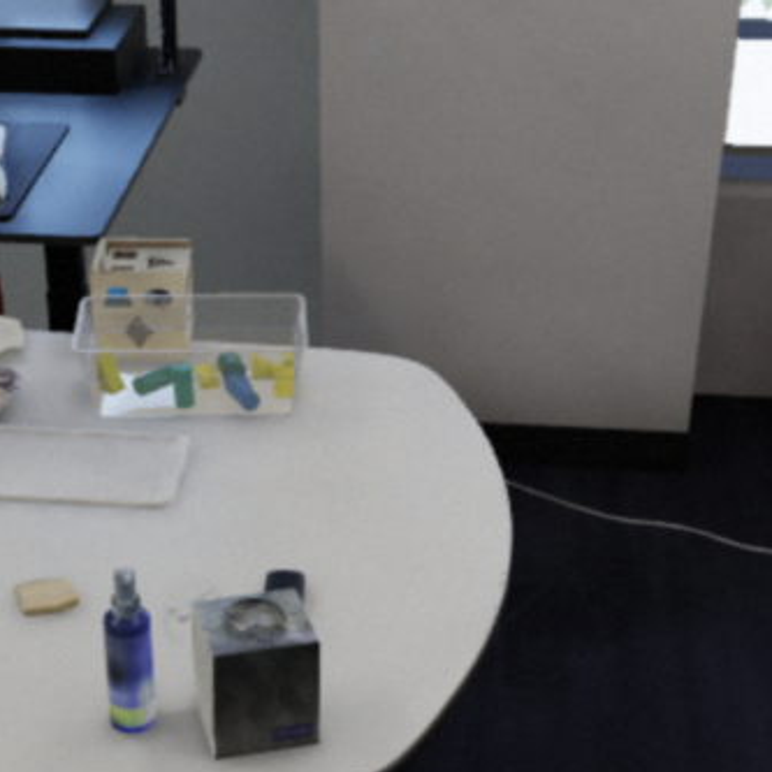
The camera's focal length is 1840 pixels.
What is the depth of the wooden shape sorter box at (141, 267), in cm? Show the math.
True span ≈ 15.0 cm
Edge pixels: (90, 267), (190, 267)
Span in the image = 190 - 90 = 100 px
Distance from the camera = focal length × true span / span in the image = 1840 × 15.0 / 100 = 276.0 cm
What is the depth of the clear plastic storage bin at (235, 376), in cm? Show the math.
True span ≈ 30.9 cm
Edge pixels: (79, 355), (301, 355)
Span in the image = 301 - 79 = 222 px
Distance from the camera = focal length × true span / span in the image = 1840 × 30.9 / 222 = 256.1 cm
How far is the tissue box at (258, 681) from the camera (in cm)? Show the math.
True span ≈ 17.1 cm
Edge pixels: (246, 593), (268, 750)
Span in the image = √((268 - 246)² + (750 - 593)²) = 159 px
Distance from the camera = focal length × true span / span in the image = 1840 × 17.1 / 159 = 197.9 cm
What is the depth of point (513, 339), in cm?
394.4
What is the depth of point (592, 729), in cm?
323.6
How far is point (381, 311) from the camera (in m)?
3.942
